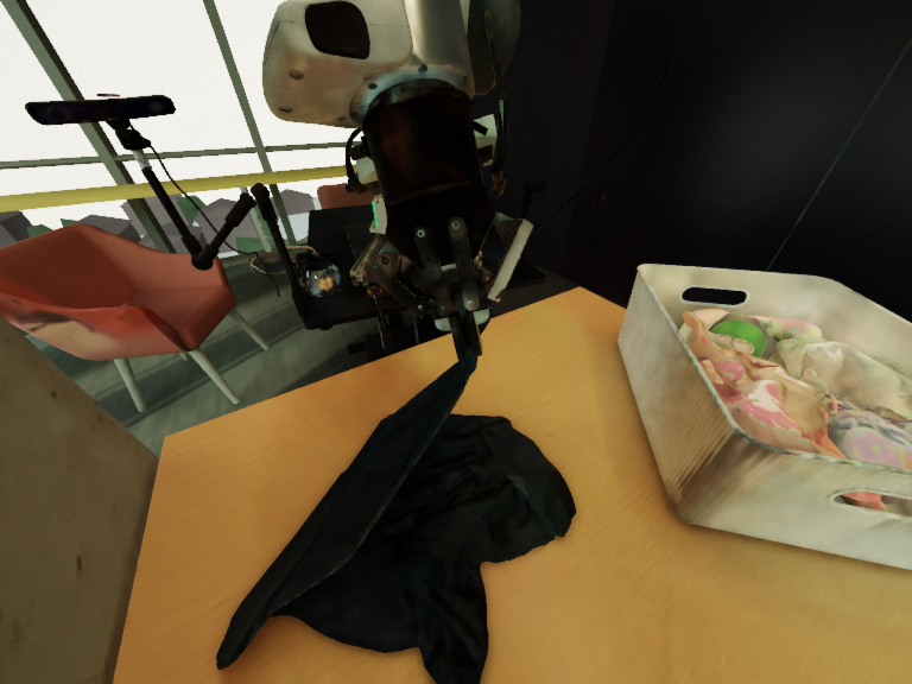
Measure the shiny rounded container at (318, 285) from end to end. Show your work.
Real size ≈ 8.0 cm
Edge pixels: (306, 282), (340, 274)
Size in pixels = √((340 - 306)² + (282 - 274)²) = 35 px
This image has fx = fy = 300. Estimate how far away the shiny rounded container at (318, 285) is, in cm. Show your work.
Distance from the camera = focal length × real size / size in pixels = 300 × 8.0 / 35 = 68.6 cm
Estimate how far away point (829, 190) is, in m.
1.226
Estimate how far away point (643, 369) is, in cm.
46.7
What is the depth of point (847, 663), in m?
0.259
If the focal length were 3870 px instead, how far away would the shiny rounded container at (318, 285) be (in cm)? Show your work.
Distance from the camera = focal length × real size / size in pixels = 3870 × 8.0 / 35 = 884.6 cm
